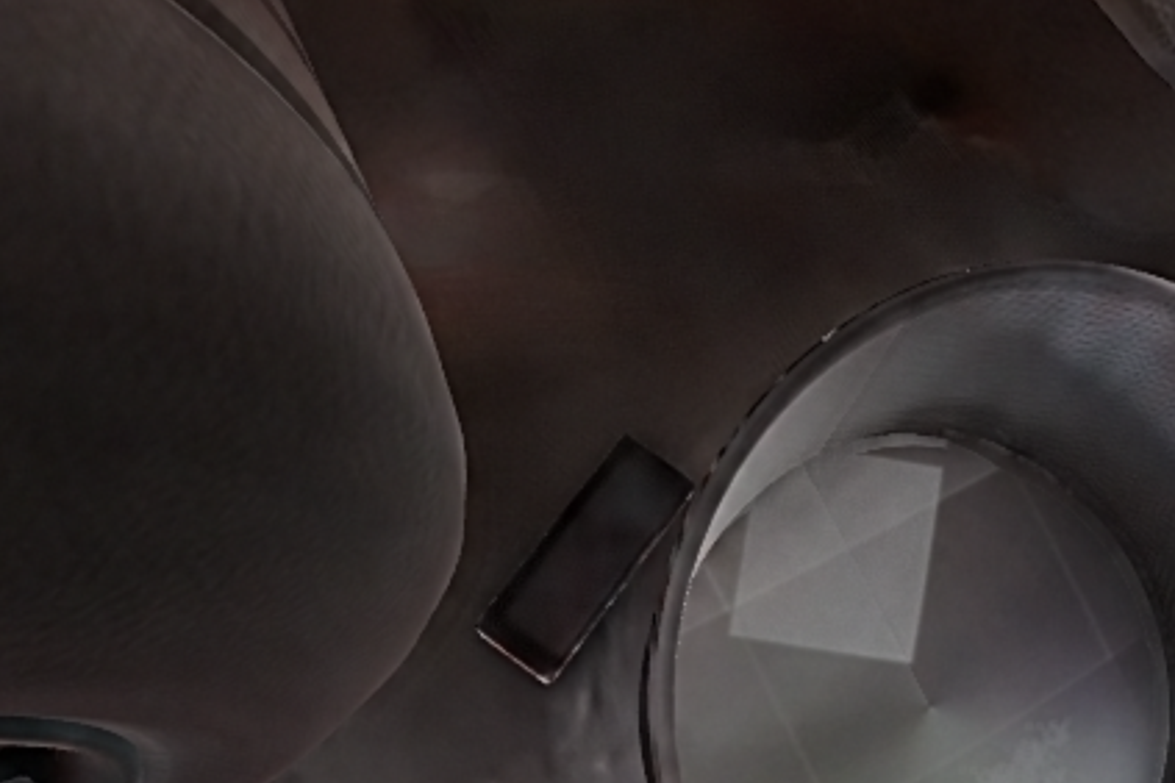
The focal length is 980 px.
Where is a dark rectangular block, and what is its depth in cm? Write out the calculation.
Pixel: (584, 565)
Edges: (510, 658), (660, 457)
Size in pixels = √((660 - 510)² + (658 - 457)²) = 251 px
True size ≈ 15.1 cm
Depth = focal length × true size / size in pixels = 980 × 15.1 / 251 = 59.0 cm
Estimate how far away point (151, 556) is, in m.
0.136
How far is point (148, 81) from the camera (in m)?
0.108
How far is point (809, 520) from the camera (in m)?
0.442
